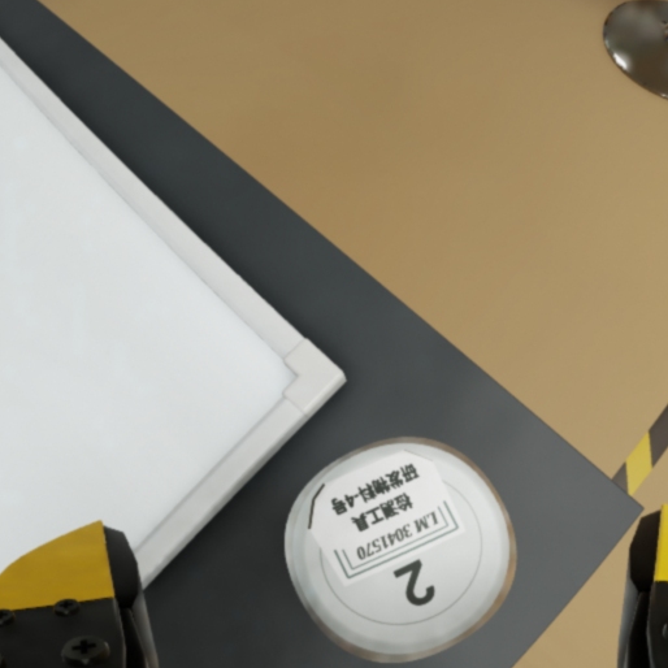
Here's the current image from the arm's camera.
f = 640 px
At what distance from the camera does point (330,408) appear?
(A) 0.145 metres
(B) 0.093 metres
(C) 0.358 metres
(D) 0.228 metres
C
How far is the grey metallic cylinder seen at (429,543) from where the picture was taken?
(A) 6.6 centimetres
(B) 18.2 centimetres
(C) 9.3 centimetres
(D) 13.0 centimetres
D
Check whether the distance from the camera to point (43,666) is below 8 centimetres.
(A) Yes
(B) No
A
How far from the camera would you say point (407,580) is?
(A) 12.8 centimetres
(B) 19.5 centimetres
A
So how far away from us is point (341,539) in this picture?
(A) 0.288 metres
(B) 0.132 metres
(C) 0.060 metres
B
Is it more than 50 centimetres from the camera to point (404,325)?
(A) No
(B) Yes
A
